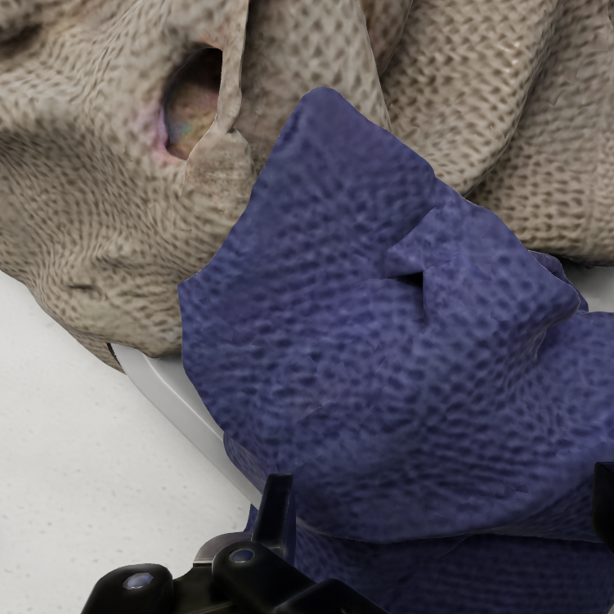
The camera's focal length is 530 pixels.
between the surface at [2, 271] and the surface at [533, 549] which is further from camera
surface at [2, 271]
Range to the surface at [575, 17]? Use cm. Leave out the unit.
17.5
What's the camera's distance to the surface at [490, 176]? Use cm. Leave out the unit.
20.0
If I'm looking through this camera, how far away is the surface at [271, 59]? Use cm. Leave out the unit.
14.4
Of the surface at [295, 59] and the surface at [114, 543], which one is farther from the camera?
surface at [114, 543]
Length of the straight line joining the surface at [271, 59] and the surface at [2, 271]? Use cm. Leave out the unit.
14.7
